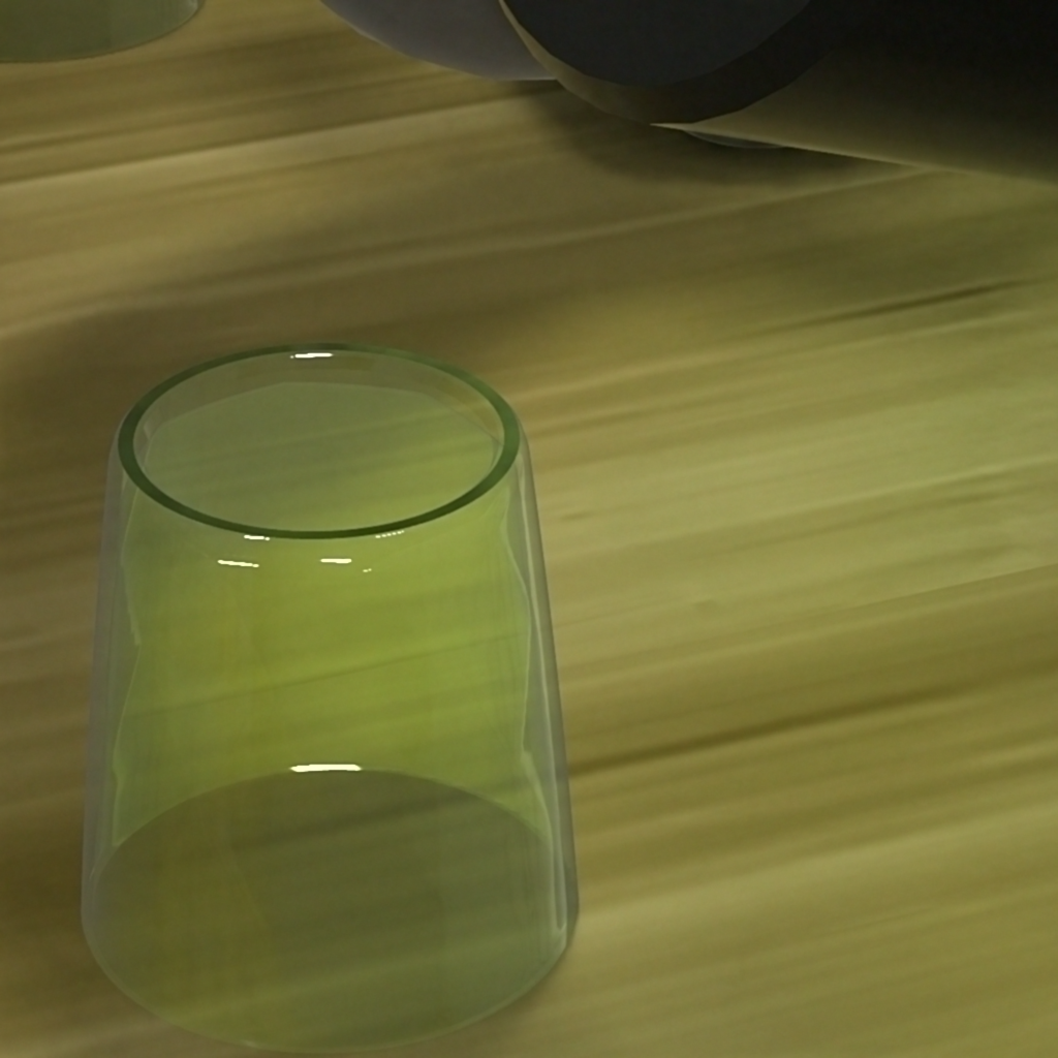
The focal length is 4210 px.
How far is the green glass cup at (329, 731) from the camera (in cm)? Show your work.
Physical size ≈ 9.9 cm
Edge pixels: (329, 343), (329, 1053)
Apparent size = 1053 - 343 = 710 px
Distance = focal length × physical size / apparent size = 4210 × 9.9 / 710 = 58.7 cm
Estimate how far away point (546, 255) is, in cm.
78.7
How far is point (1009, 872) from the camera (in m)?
0.616
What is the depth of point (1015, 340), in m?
0.759
